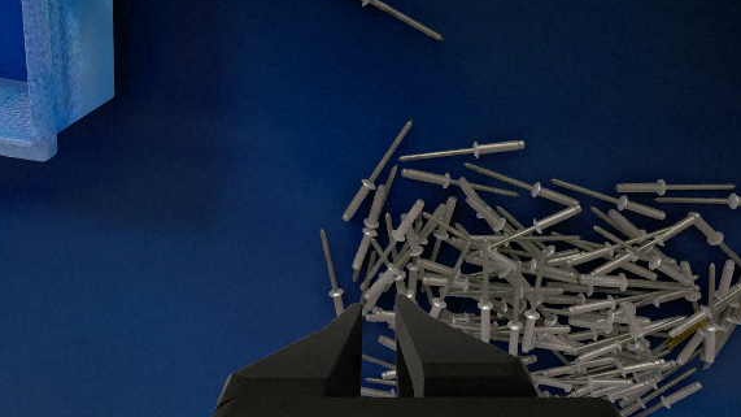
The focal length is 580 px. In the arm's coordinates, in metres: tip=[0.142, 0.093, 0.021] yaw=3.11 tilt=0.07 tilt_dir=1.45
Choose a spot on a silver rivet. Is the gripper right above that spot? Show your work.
Silver rivet: at (485, 334)
Where the gripper would land: (380, 232)
Gap right in the image: about 0.042 m
Gap up in the image: about -0.037 m
Image right, in the arm's axes = (cos(yaw), sin(yaw)) = (cos(3.11), sin(3.11)) = (-1.000, 0.032)
Image up, in the arm's axes = (-sin(yaw), cos(yaw)) = (-0.032, -1.000)
Move = gap right * image right + gap up * image up = 0.042 * (-1.000, 0.032) + (-0.037) * (-0.032, -1.000) = (-0.041, 0.038) m
New position = tip + move = (0.142, 0.093) + (-0.041, 0.038) = (0.101, 0.131) m
Distance to move = sqrt((-0.041)^2 + 0.038^2) = 0.056 m
Lined up (within 0.02 m)? 0.056 >= 0.02, so no
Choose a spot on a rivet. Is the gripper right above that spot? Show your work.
Rivet: at (496, 261)
Where the gripper would land: (380, 232)
Gap right in the image: about 0.045 m
Gap up in the image: about -0.008 m
Image right, in the arm's axes = (cos(yaw), sin(yaw)) = (cos(3.11), sin(3.11)) = (-1.000, 0.032)
Image up, in the arm's axes = (-sin(yaw), cos(yaw)) = (-0.032, -1.000)
Move = gap right * image right + gap up * image up = 0.045 * (-1.000, 0.032) + (-0.008) * (-0.032, -1.000) = (-0.045, 0.009) m
New position = tip + move = (0.142, 0.093) + (-0.045, 0.009) = (0.097, 0.102) m
Distance to move = sqrt((-0.045)^2 + 0.009^2) = 0.046 m
Lined up (within 0.02 m)? 0.046 >= 0.02, so no
